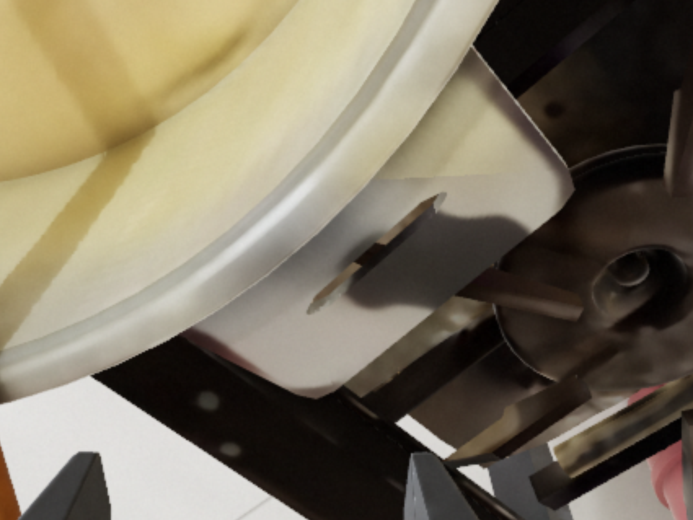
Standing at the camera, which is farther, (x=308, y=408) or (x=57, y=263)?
(x=308, y=408)

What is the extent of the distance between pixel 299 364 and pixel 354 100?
0.221 feet

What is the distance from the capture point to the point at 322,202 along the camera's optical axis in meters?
0.159

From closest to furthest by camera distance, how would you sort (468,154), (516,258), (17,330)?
(468,154), (17,330), (516,258)

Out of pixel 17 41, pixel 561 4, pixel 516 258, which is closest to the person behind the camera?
pixel 17 41

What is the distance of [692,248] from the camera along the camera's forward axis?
0.378 meters

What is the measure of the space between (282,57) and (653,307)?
0.266 meters

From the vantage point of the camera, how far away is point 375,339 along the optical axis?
0.189 metres

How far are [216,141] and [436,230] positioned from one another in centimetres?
6.3

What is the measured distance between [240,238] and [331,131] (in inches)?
1.10

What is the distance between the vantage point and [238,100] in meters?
0.213

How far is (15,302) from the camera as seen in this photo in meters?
0.194

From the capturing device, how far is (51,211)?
0.226 m

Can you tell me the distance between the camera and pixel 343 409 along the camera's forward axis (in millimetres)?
383

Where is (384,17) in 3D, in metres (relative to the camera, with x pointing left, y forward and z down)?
(-0.007, 0.155, -0.044)

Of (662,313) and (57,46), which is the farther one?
(662,313)

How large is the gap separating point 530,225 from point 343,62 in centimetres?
5.0

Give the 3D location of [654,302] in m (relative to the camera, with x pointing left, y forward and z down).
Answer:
(-0.144, 0.407, 0.020)

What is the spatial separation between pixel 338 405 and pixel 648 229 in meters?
0.154

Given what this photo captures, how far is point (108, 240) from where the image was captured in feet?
0.656

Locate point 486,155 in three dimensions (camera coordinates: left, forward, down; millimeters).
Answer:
(-27, 165, -20)

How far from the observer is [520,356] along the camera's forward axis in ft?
1.345

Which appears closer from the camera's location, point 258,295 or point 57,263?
point 258,295
